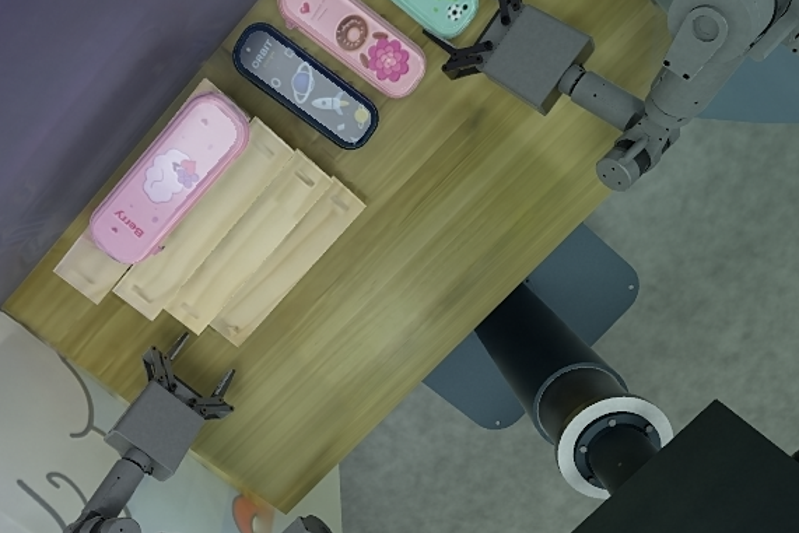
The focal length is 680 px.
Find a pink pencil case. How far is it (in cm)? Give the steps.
Pixel: (137, 196)
Opposite edges: (107, 254), (235, 105)
Apparent span = √((235 − 107)² + (254 − 105)²) = 196 px
True span ≈ 21.7 cm
Distance = focal length × true span / apparent span = 680 × 21.7 / 196 = 75.3 cm
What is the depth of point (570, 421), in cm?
93.8
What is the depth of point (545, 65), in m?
0.82
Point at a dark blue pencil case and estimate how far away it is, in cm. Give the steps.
Pixel: (273, 51)
Opposite edges: (239, 37), (370, 135)
Apparent span = √((370 − 239)² + (135 − 37)²) = 164 px
True span ≈ 21.8 cm
Distance = focal length × true span / apparent span = 680 × 21.8 / 164 = 90.4 cm
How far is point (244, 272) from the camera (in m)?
0.94
